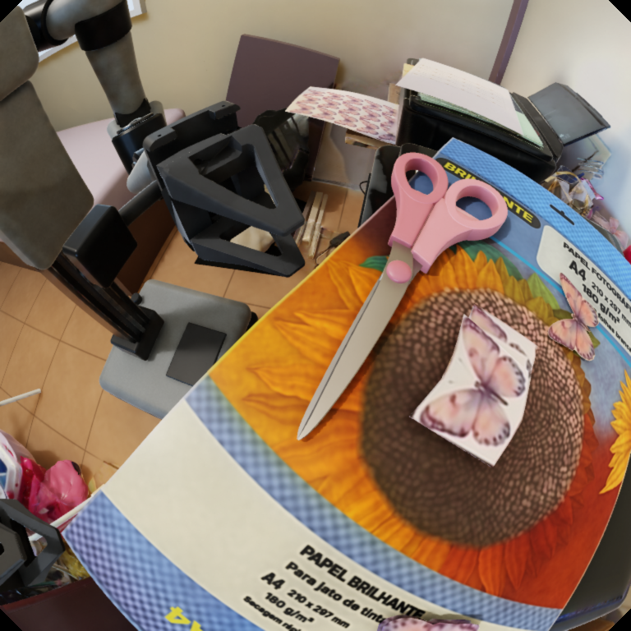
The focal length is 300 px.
<question>how far away is the butterfly sheet located at (359, 110) from the camera in this shot
Give it in centimeters. No need to be exact.</question>
<answer>Around 52 cm</answer>
<question>How much distance separates the camera from the white paper sheet located at (423, 75), in centimeters? No need to be exact.</question>
<answer>Around 39 cm</answer>
<question>Camera-to-pink paper butterfly located at (573, 333) range, in centimeters? No need to be exact.</question>
<answer>Around 13 cm</answer>
<question>Can you tell how far the pink scissors located at (450, 218) is from the camera, in centimeters? No need to be exact.</question>
<answer>Around 15 cm</answer>
<question>how far is it the pink paper butterfly located at (573, 333) to the butterfly sheet located at (359, 110)
Give it in centimeters. No need to be exact.</question>
<answer>Around 59 cm</answer>
<question>Which one is less deep in the scene, the point at (33, 490) or the point at (448, 237)?</question>
<answer>The point at (448, 237)</answer>
